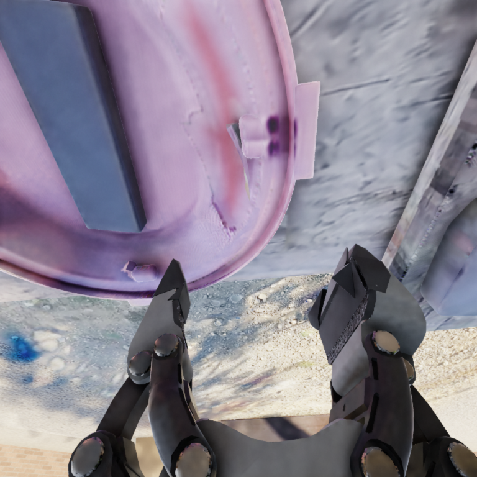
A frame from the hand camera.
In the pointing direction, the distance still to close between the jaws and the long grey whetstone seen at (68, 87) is 7.1 centimetres.
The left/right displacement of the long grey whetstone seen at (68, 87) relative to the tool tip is 11.0 centimetres to the left.
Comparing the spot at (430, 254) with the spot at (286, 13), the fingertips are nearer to the spot at (286, 13).
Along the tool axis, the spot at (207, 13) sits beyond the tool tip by 6.4 centimetres.
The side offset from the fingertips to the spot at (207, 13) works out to 2.4 centimetres to the left.
